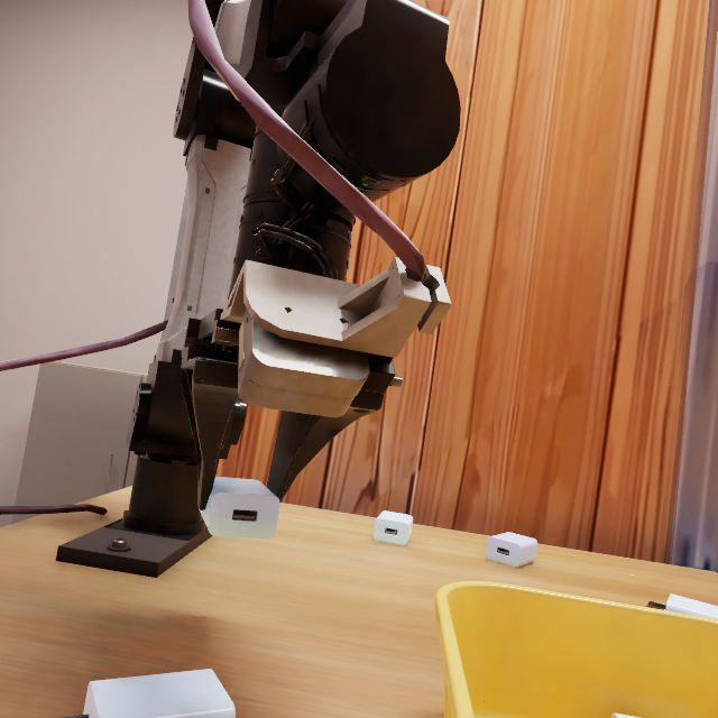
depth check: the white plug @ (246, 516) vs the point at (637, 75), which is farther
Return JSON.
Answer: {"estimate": "point at (637, 75)"}
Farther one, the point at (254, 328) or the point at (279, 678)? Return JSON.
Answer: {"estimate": "point at (279, 678)"}
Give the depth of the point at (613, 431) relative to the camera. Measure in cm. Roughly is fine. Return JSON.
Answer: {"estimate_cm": 83}
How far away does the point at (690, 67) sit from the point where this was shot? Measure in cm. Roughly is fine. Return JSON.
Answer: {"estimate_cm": 85}
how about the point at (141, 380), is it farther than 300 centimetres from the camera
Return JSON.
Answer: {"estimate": false}
